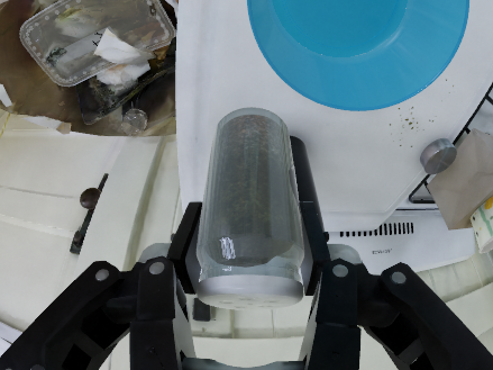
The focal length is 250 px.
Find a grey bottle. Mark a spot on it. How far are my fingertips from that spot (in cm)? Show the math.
Where the fingertips would meet: pixel (251, 216), depth: about 11.6 cm
Grey bottle: pixel (271, 227), depth: about 8.1 cm
Ahead = object depth - fingertip depth = 8.1 - 11.6 = -3.5 cm
Right of the fingertips: about 0.8 cm
Down from the fingertips: about -0.4 cm
Distance = sqrt(ahead^2 + right^2 + down^2) = sqrt((-3.5)^2 + 0.8^2 + (-0.4)^2) = 3.6 cm
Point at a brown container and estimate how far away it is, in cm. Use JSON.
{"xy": [484, 162], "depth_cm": 20.5}
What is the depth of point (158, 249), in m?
0.084
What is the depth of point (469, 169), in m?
0.227
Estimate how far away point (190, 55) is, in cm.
15.4
